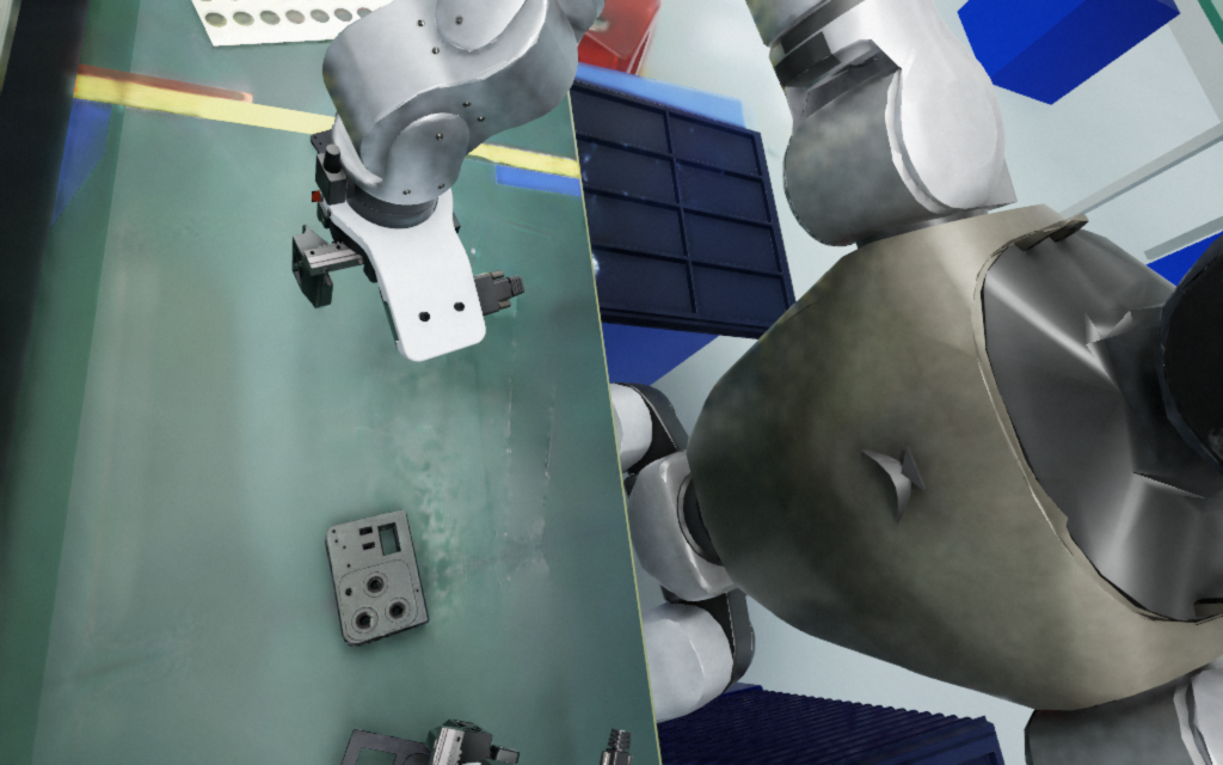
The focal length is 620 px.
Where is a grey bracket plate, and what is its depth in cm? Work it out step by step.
Position in the image: (398, 564)
Edges: (363, 518), (386, 634)
Apparent span = √((386 - 363)² + (634 - 518)²) = 118 px
Real span ≈ 7.4 cm
Depth = focal length × real span / apparent span = 620 × 7.4 / 118 = 38.9 cm
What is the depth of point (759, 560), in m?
0.40
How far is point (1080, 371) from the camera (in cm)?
22.5
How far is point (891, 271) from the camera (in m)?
0.27
